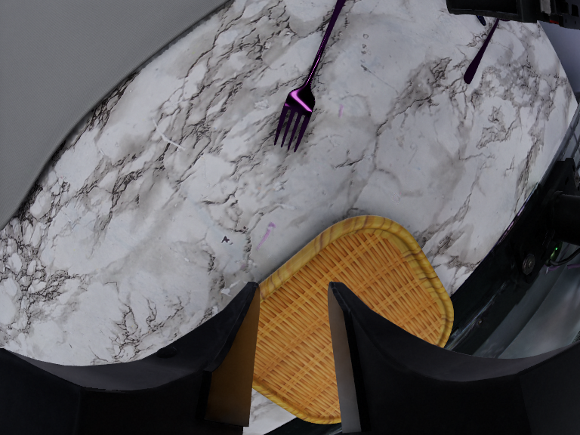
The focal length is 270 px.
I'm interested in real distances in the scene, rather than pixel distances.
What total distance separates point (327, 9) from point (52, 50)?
28.6 cm

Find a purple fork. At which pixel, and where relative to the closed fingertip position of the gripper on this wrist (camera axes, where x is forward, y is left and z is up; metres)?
(299, 95), offset (0.080, -0.007, 0.128)

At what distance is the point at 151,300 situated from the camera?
8.55 inches

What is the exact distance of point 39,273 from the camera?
198 millimetres

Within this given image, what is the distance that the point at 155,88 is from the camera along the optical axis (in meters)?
0.191

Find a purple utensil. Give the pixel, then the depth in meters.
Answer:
[467, 78], 0.217 meters

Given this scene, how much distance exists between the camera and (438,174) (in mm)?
231

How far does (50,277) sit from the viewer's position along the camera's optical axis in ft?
0.657

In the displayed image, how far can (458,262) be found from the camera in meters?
0.249

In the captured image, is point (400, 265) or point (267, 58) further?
point (400, 265)

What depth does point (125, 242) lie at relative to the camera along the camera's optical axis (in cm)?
20.7

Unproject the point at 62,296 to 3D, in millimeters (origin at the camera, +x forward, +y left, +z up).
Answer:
(205, 243, -84)

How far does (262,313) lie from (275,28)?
24.5 centimetres

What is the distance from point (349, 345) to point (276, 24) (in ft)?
0.797

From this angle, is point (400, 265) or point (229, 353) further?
point (400, 265)

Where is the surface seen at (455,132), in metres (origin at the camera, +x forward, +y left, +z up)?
(0.227, -0.169, 0.086)

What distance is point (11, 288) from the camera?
193mm

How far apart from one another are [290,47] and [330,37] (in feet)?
0.127

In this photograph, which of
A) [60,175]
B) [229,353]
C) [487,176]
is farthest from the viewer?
[487,176]
